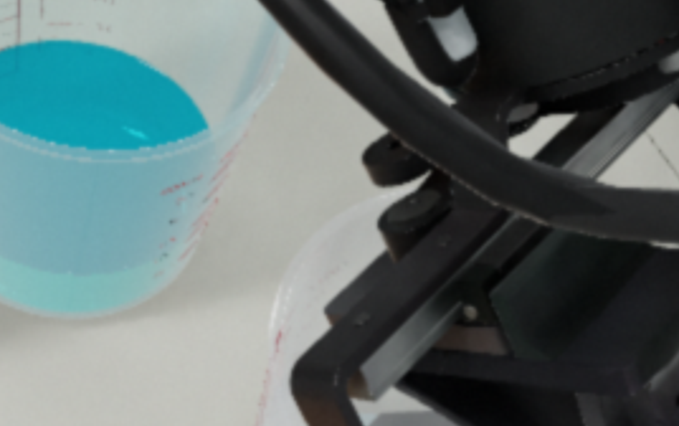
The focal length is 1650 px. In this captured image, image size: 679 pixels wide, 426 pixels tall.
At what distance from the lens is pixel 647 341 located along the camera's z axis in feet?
0.769

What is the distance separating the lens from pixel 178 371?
429 mm

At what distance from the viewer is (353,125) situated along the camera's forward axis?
49.0 cm

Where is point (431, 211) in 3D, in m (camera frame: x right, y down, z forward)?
(0.015, 0.000, 0.263)

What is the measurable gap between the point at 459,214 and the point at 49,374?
19.3 centimetres

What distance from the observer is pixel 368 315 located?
0.782 ft

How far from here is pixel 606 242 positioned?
0.828 feet

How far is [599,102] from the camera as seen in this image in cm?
26.3

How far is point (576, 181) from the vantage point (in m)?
0.175

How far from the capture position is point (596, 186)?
17.5 cm

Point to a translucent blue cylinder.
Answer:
(36, 102)

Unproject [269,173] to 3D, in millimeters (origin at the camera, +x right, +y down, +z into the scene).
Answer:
(-20, -11, 473)

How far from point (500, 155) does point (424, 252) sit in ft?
0.253
